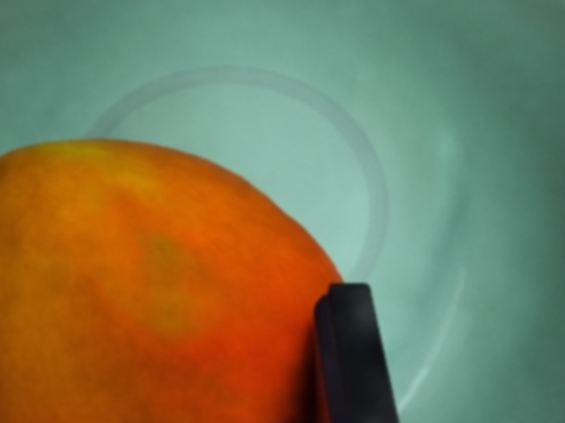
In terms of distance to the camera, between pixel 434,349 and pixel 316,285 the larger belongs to pixel 434,349.
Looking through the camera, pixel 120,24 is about 24.2 cm away.
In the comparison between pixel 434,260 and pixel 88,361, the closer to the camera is pixel 88,361.
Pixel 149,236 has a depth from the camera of 15.5 cm.
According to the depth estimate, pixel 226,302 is 15.6 cm from the camera.
